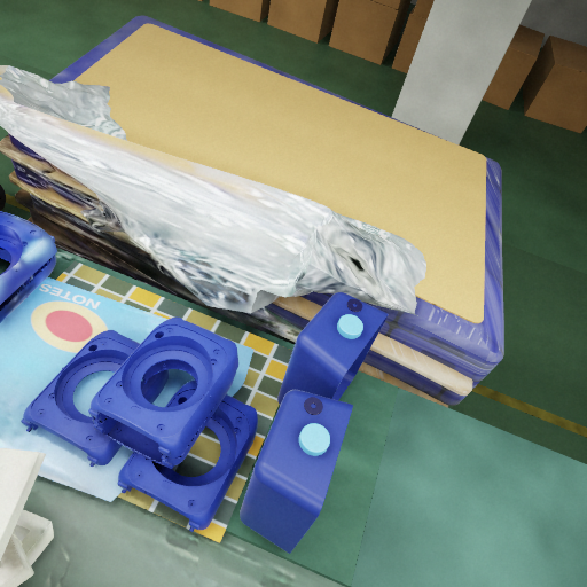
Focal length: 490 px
Question: what is distance of the blue housing at pixel (18, 233) to the camera
Answer in a sentence.
Answer: The depth at the blue housing at pixel (18, 233) is 0.964 m.

Question: Determine whether the spot at pixel (55, 266) is positioned farther from the camera than the spot at pixel (498, 173).
Answer: no

Question: Please identify which of the loose stretch film at pixel (248, 268) and the spot at pixel (218, 463) is nearest the camera. Answer in a sentence.
Answer: Of the spot at pixel (218, 463) and the loose stretch film at pixel (248, 268), the one nearer the lens is the spot at pixel (218, 463).

Question: Distance of the checkered booklet at pixel (260, 391) from the lens? Answer in a sentence.
Answer: The image puts the checkered booklet at pixel (260, 391) at a depth of 0.971 m.

Question: Compute the depth of the spot at pixel (122, 314) in camera coordinates. Answer in a sentence.
Answer: Along the camera's viewing axis, the spot at pixel (122, 314) is 1.024 m out.

Question: Compute the depth of the spot at pixel (447, 488) in camera coordinates. Answer in a sentence.
Answer: Looking through the camera, the spot at pixel (447, 488) is about 0.916 m away.

